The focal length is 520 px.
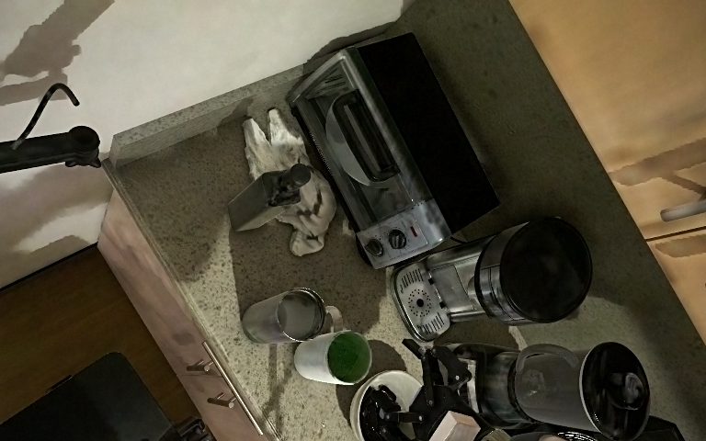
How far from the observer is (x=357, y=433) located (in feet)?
2.93

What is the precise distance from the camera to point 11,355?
1.45 meters

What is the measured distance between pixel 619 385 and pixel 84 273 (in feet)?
4.78

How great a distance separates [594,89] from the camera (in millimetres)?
523

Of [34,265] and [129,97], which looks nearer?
[129,97]

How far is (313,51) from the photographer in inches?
37.54

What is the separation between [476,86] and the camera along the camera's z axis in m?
0.99

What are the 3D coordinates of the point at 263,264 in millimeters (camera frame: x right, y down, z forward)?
(-165, 80, 960)

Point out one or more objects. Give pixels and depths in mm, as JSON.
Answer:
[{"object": "blender jug", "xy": [552, 385], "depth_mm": 873}, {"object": "white mug", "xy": [351, 347], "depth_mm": 900}, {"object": "dark rectangular bottle", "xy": [273, 194], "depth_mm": 774}, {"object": "toaster oven", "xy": [404, 135], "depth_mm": 923}, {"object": "coffee maker", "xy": [525, 272], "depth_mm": 829}]

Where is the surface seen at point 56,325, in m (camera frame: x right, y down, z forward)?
(-0.862, 0.306, 1.517)

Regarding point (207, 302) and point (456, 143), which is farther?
point (456, 143)

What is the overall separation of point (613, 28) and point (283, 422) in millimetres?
768

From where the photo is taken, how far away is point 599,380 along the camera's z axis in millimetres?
817

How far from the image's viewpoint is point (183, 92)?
783mm

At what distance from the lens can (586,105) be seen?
1.759 ft

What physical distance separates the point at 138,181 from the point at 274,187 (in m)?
0.28

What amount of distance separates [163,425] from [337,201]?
51.6 cm

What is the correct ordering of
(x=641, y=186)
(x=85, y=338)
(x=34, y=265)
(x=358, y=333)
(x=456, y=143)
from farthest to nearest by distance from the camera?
(x=85, y=338), (x=34, y=265), (x=456, y=143), (x=358, y=333), (x=641, y=186)
